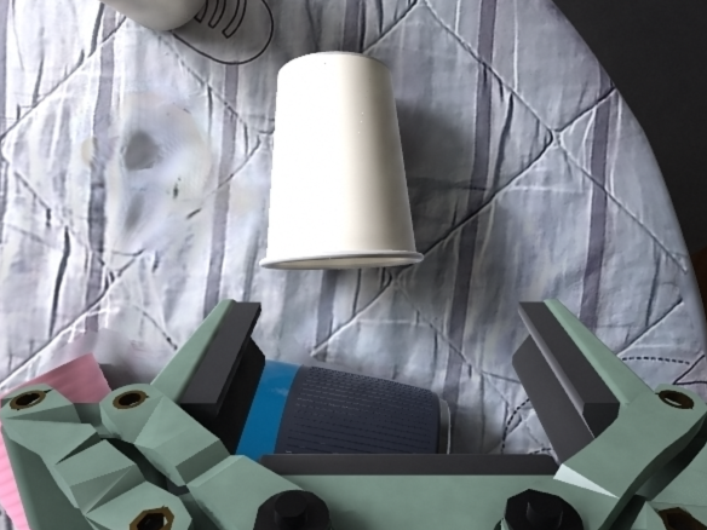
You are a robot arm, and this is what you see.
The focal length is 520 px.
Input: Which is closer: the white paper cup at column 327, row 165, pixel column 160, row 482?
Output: pixel column 160, row 482
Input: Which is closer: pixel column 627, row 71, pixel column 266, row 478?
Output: pixel column 266, row 478
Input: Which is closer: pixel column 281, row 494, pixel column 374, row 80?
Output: pixel column 281, row 494
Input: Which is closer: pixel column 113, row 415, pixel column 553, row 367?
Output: pixel column 113, row 415
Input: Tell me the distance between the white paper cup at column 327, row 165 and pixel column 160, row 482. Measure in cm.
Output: 13.2 cm
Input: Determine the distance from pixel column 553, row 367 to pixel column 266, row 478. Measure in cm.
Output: 7.6 cm
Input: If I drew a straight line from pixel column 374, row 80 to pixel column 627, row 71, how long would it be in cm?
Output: 51.3 cm
